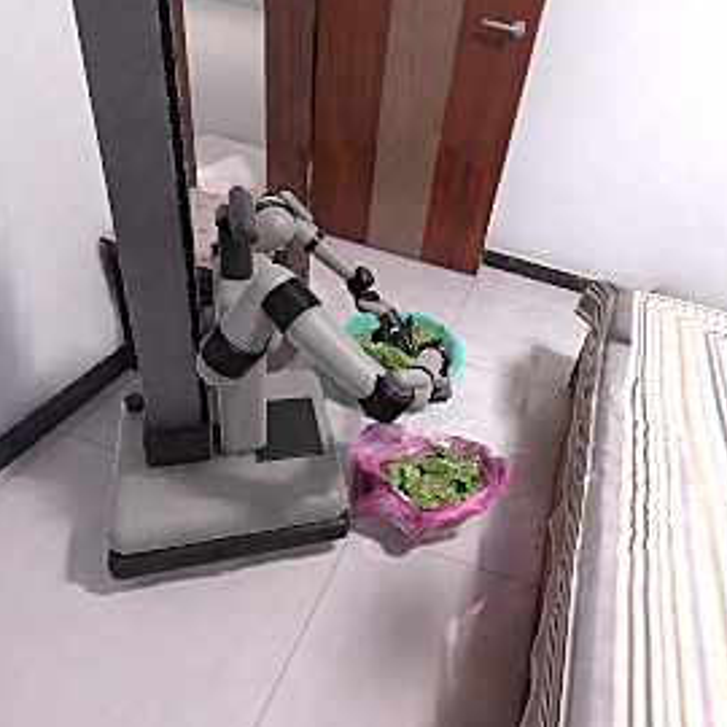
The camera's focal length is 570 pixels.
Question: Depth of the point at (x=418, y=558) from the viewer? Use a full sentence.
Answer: The point at (x=418, y=558) appears at a camera distance of 4.6 ft.

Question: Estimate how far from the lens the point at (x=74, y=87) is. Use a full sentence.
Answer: The distance from the camera to the point at (x=74, y=87) is 4.6 ft.

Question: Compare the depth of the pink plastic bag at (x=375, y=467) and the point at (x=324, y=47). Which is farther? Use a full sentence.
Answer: Of the pink plastic bag at (x=375, y=467) and the point at (x=324, y=47), the one farther from the camera is the point at (x=324, y=47).

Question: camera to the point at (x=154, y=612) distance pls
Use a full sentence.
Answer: Relative to the camera, the point at (x=154, y=612) sits at a depth of 4.2 ft.

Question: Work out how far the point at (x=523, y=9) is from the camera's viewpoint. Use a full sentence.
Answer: The point at (x=523, y=9) lies at roughly 6.2 ft from the camera.

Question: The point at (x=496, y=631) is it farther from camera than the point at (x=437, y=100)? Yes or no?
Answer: no

